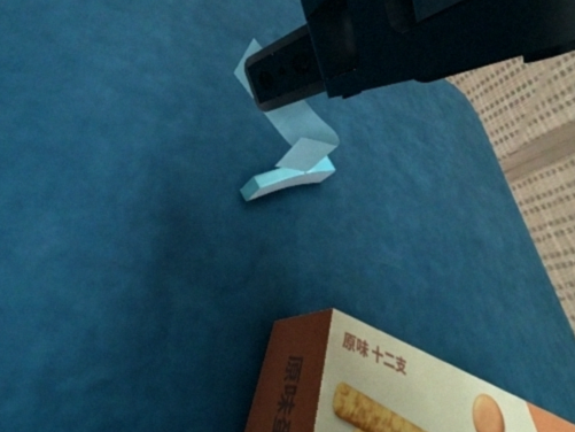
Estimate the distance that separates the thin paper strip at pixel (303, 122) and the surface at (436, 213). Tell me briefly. I'd say 26.6 centimeters.
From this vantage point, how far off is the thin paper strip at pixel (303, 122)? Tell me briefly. 12.3 centimeters from the camera.
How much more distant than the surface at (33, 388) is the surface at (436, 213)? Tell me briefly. About 23.2 centimeters.
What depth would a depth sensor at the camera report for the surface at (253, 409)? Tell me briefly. Roughly 14.8 centimeters.
